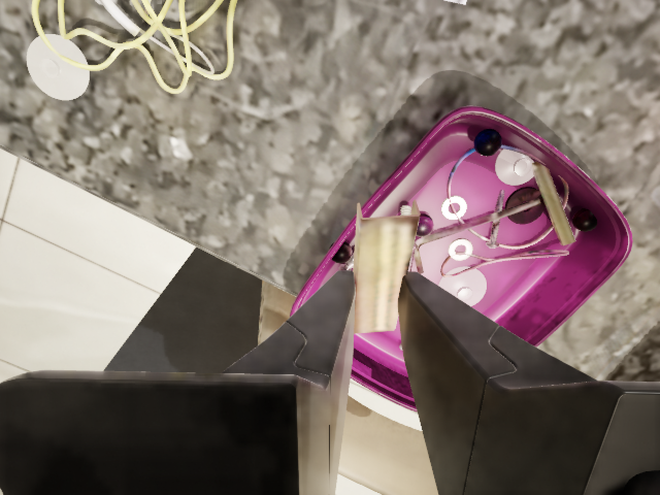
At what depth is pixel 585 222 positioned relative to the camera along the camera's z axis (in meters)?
0.24

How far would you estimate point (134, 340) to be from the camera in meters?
0.43

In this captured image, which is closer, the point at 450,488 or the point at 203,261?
the point at 450,488

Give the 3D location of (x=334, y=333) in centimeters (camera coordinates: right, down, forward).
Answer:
(0.1, 1.4, 7.2)

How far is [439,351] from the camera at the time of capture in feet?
0.25

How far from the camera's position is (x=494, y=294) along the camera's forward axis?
0.888 ft

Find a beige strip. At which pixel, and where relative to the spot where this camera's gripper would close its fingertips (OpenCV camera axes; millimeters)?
(373, 276), offset (0, -4, -8)

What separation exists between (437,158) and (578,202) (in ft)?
0.27

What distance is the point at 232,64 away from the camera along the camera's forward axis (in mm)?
220

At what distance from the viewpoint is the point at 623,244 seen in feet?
0.75

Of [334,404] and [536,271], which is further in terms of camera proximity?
[536,271]

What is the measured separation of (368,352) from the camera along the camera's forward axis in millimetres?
288

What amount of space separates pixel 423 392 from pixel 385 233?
3.3 centimetres

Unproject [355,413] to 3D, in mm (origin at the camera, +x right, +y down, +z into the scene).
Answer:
(19, 125, 326)

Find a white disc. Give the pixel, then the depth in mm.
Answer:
(41, 62), 217 mm

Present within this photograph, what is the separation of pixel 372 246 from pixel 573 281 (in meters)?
0.20

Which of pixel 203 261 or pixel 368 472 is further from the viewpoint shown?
pixel 203 261

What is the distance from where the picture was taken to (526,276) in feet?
0.87

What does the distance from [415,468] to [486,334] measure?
29.3 centimetres
